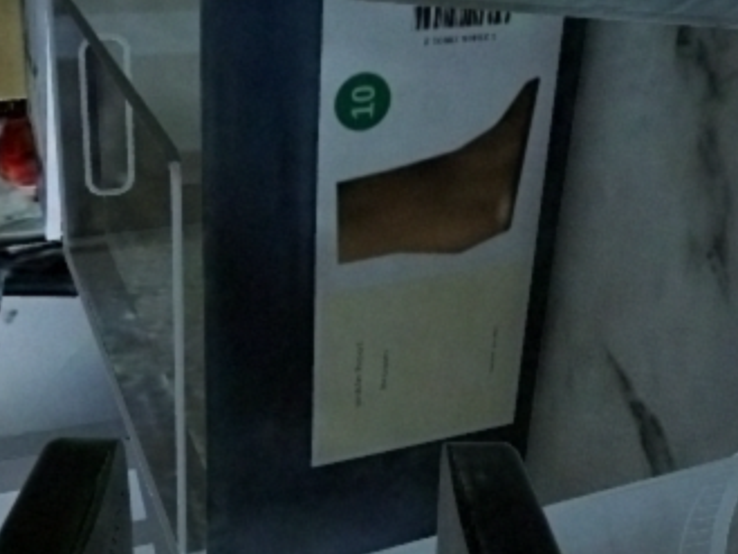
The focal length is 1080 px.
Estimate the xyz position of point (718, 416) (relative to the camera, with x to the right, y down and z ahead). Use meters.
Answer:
(0.091, 0.036, 0.292)

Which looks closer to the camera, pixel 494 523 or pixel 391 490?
pixel 494 523

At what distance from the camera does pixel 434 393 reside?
14.05 inches

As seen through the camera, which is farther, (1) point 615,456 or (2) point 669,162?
(1) point 615,456

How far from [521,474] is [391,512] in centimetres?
28.8

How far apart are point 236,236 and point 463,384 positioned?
0.100 m

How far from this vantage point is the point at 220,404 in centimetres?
32.6

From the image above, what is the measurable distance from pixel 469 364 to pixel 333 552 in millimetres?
80

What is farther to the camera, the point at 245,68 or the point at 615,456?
the point at 615,456

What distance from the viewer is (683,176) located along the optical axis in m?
0.292

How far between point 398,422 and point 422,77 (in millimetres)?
116

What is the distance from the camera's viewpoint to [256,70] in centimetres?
28.5

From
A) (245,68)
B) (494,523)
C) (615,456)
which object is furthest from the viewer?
(615,456)

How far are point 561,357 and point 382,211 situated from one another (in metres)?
0.085

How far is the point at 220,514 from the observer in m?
0.345

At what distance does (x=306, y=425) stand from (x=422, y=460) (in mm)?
49

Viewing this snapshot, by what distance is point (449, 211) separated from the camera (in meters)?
0.328

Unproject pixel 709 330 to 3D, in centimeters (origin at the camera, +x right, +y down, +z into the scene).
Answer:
(8.9, 1.4, 29.0)

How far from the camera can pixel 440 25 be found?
0.983ft

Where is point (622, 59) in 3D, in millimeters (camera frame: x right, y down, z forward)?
(71, -61, 309)

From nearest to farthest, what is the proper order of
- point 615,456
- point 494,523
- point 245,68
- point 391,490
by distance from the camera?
point 494,523
point 245,68
point 615,456
point 391,490

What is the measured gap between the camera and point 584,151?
33.2 centimetres

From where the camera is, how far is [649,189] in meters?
0.305
